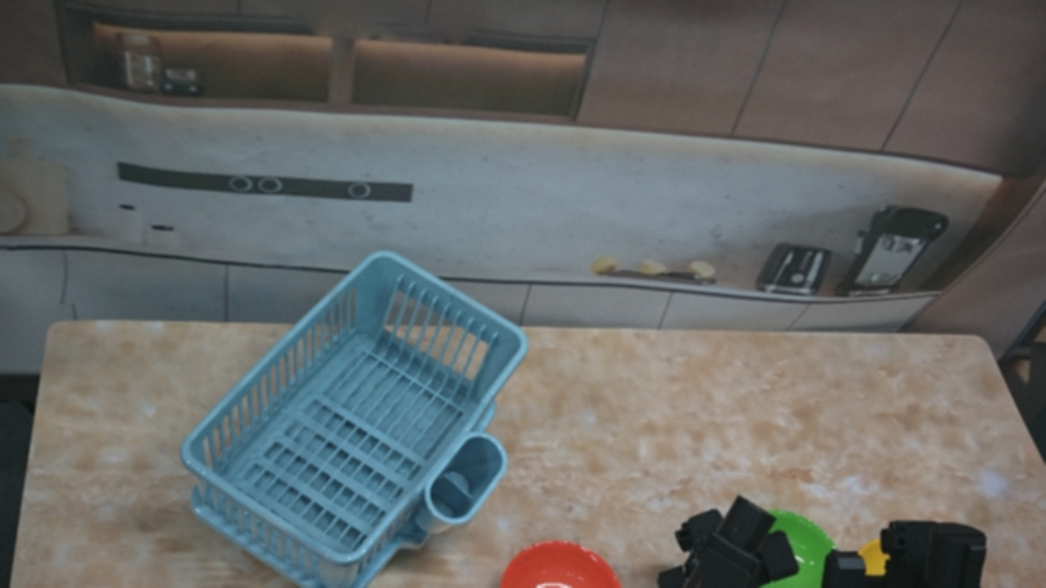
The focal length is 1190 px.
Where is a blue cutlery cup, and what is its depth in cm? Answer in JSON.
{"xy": [454, 493], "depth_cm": 161.9}
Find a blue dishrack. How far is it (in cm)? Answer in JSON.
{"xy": [326, 449], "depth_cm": 168.7}
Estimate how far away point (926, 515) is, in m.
1.868
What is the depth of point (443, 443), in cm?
171.5
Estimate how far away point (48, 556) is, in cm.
155.7
